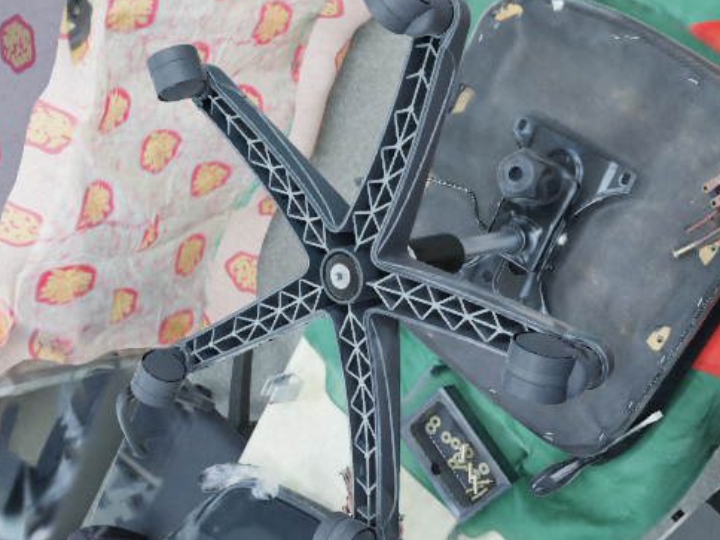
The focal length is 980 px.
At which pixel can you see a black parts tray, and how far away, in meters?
(457, 500), 1.409 meters

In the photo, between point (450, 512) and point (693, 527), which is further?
point (450, 512)

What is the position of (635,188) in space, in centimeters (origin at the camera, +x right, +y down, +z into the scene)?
(33.4, -9.9, 119.2)

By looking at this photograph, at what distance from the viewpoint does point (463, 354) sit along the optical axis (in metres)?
1.367

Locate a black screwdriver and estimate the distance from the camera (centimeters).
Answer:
[557,479], 131.8 centimeters

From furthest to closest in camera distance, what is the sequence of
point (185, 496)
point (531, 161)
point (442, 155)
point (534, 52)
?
point (185, 496) > point (442, 155) > point (534, 52) > point (531, 161)

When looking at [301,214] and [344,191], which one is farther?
[344,191]

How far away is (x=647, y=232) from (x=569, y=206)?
0.328ft

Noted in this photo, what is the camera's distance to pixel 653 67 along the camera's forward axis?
1.162 metres

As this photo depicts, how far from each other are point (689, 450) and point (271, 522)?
0.689 m

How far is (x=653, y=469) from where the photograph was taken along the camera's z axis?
1270mm

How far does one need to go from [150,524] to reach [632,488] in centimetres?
141.6

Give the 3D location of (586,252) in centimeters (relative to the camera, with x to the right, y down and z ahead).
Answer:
(28.6, -2.3, 124.1)

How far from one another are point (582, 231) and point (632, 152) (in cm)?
11.7

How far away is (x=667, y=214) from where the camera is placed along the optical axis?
1174 mm

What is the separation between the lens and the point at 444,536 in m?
1.471

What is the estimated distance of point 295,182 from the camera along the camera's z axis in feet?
3.312

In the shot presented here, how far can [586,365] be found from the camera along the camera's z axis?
30.39 inches

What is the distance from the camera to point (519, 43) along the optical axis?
49.65 inches
